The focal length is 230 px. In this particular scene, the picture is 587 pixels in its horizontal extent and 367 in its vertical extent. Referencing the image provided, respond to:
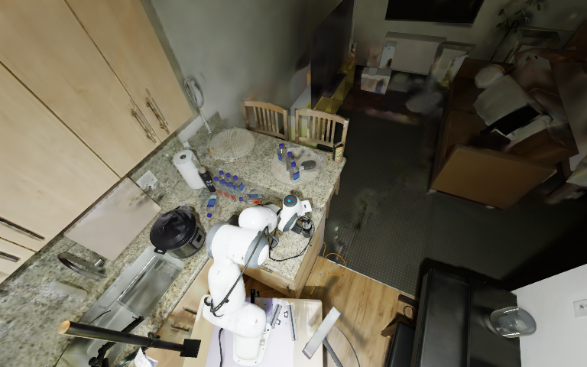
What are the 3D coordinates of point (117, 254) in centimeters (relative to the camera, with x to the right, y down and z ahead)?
(-114.4, 46.4, 151.4)

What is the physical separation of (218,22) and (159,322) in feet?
6.763

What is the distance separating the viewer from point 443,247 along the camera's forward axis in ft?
7.456

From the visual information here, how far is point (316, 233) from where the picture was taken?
177.1cm

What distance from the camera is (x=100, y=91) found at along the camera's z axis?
0.957 m

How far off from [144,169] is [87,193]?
58.4cm

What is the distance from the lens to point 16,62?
0.732 meters

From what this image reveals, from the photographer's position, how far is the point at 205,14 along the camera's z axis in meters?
1.669

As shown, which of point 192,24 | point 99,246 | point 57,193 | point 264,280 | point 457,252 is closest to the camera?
point 57,193

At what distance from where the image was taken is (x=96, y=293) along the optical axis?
138.8cm

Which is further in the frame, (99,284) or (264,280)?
(264,280)

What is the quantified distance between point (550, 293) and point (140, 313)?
2.238 metres

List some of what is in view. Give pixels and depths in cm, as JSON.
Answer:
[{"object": "cabinet door", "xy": [99, 115], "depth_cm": 98.1}, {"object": "round mat", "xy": [241, 141], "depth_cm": 195.5}, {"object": "cutting board", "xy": [100, 220], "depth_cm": 138.5}]

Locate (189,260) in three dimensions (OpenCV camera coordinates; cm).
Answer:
(-65.6, 48.7, 147.6)

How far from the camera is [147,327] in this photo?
126.1 cm

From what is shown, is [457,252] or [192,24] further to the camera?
[457,252]

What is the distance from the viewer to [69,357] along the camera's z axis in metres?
1.257

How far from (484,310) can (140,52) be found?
7.073 ft
